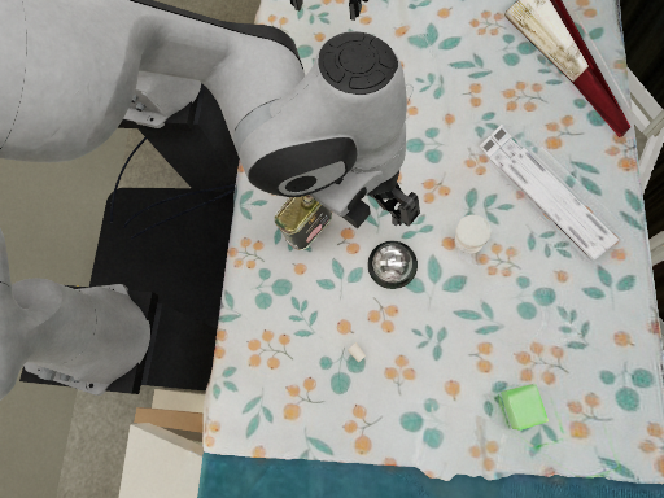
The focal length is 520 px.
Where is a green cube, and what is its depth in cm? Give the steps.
Position in the image: (533, 411)
Edge pixels: (518, 388), (530, 426)
Size in the image = sqrt((530 - 518)^2 + (426 - 388)^2) = 40 px
Actual size ≈ 5.5 cm
Depth = focal length * actual size / size in the image = 520 * 5.5 / 40 = 71.5 cm
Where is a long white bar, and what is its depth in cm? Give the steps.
Position in the image: (588, 236)
Edge pixels: (490, 135), (605, 250)
Size in the image = sqrt((605 - 490)^2 + (250 - 135)^2) = 163 px
Actual size ≈ 27.5 cm
Depth = focal length * actual size / size in the image = 520 * 27.5 / 163 = 87.7 cm
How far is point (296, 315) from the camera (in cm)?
87.8
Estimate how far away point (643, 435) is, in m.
0.77
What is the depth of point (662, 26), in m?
1.40
